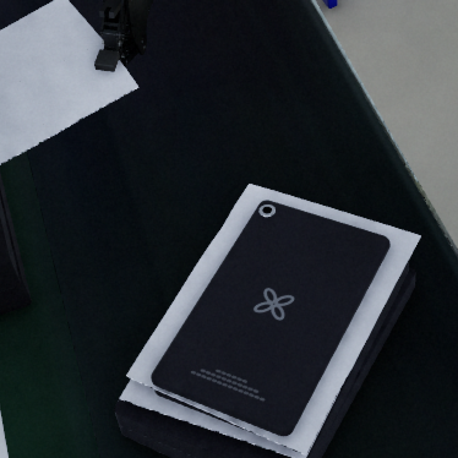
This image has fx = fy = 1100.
**Question:** is the small tablet seen at (272, 364) thinner than 0.07 m across
Return JSON.
**Answer:** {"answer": false}

